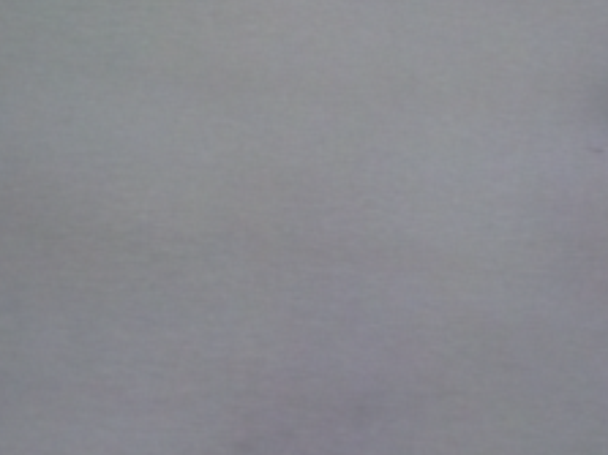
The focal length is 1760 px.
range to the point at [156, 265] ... 17.2 inches
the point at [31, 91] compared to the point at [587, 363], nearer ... the point at [587, 363]
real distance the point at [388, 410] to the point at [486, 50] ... 6.4 inches
